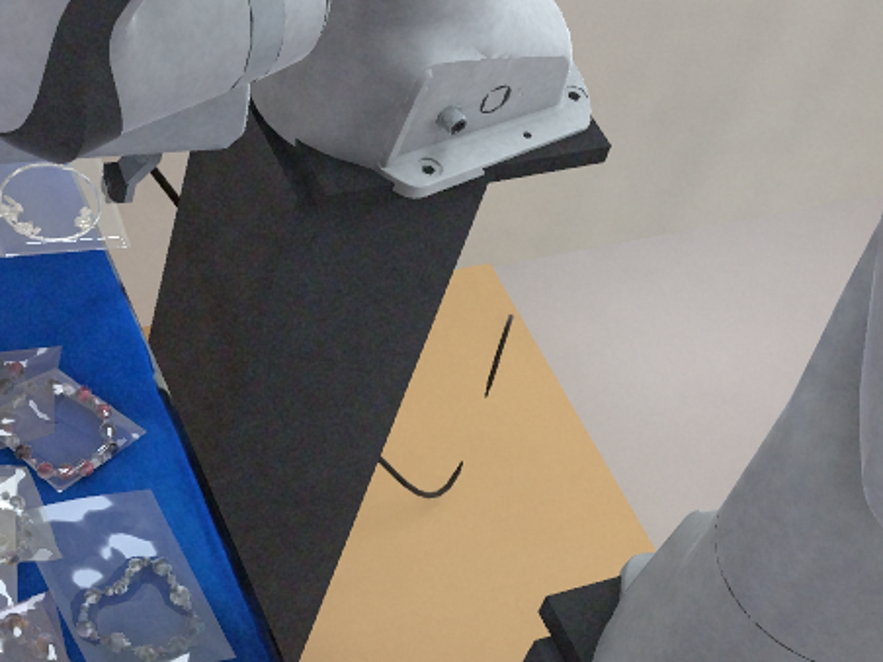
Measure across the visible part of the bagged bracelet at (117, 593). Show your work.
Real span ≈ 7.1 cm
Endpoints: (64, 620), (185, 559)
Apparent span = √((185 - 64)² + (620 - 559)²) = 136 px
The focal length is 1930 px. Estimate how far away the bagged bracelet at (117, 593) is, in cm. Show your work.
Distance = focal length · real span / apparent span = 1930 · 7.1 / 136 = 100.8 cm
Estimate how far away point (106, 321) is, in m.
1.079
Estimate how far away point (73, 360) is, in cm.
105.8
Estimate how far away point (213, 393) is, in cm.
136.8
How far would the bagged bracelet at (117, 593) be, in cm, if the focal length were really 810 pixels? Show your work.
Distance = focal length · real span / apparent span = 810 · 7.1 / 136 = 42.3 cm
